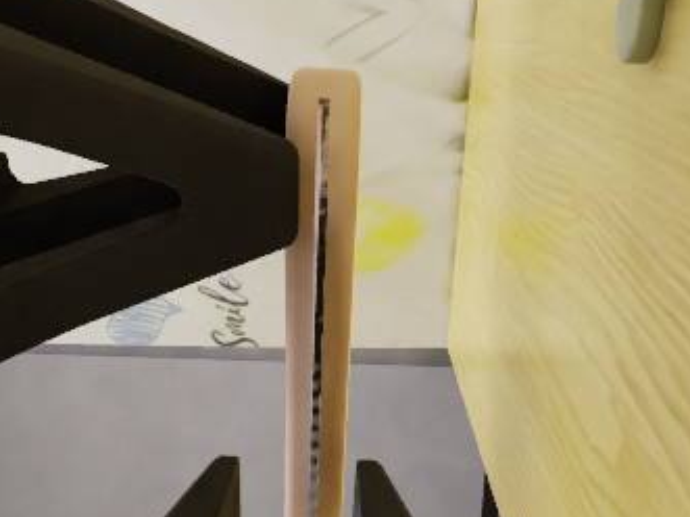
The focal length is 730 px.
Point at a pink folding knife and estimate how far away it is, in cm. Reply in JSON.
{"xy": [332, 192], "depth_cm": 10.0}
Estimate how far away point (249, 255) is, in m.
0.100
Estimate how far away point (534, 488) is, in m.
0.407
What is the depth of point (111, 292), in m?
0.098
